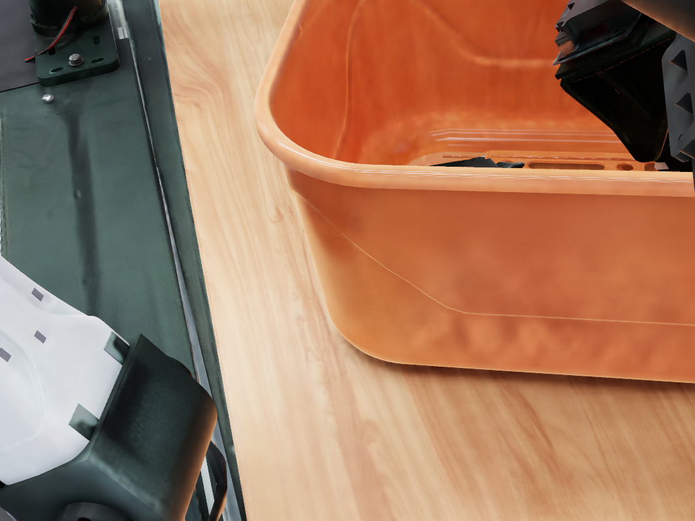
1. Which of these is closer to the viewer: point column 297, row 471 or point column 85, row 456?
Should be point column 85, row 456.
2. Farther one, point column 99, row 20 or point column 537, row 481?
Farther: point column 99, row 20
3. In terms of distance from the camera, does point column 335, row 422 exceed point column 167, row 370?
yes
4. What is the direct line distance between point column 537, row 481 and point column 297, row 471?
About 12.9 cm, straight-line.
5. depth of point column 291, row 87
That's 58.7 cm.
